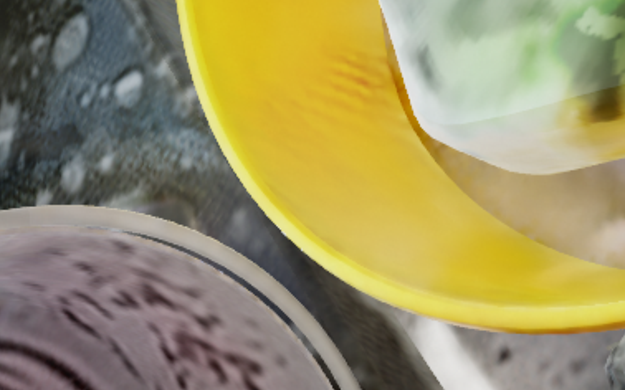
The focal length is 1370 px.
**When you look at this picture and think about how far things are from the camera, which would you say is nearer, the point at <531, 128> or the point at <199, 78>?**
the point at <531, 128>

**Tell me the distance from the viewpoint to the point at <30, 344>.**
24.9cm

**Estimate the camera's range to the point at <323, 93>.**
20.7cm

